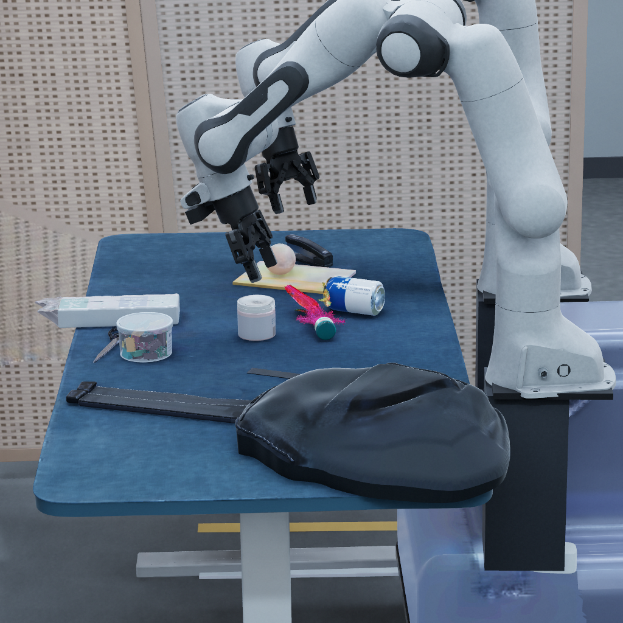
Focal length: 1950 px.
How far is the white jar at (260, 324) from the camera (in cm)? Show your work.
Actual size ≈ 7.0 cm
Edges: (237, 324), (275, 324)
Size in pixels = 275 - 237 = 38 px
Depth = focal length · actual size / size in pixels = 1950 · 7.0 / 38 = 359.2 cm
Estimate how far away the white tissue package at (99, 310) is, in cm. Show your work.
Actual size ≈ 26.8 cm
Edges: (38, 312), (179, 309)
Size in pixels = √((179 - 38)² + (312 - 309)²) = 141 px
Depth = focal length · actual size / size in pixels = 1950 · 26.8 / 141 = 370.6 cm
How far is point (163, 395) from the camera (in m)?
3.331
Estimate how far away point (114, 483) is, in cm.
300.7
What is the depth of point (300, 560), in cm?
429.0
